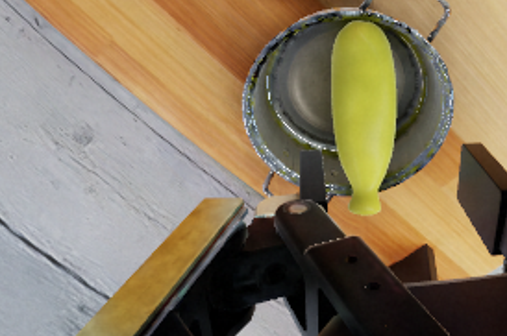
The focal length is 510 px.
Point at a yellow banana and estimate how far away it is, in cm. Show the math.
Position in the image: (369, 78)
Edge pixels: (333, 118), (395, 118)
Size in the image = 395 - 333 = 62 px
Real size ≈ 3.0 cm
Depth = focal length · real size / size in the image = 510 · 3.0 / 62 = 24.7 cm
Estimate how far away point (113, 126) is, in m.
0.24
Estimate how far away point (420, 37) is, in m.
0.21
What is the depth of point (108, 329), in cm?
7.3
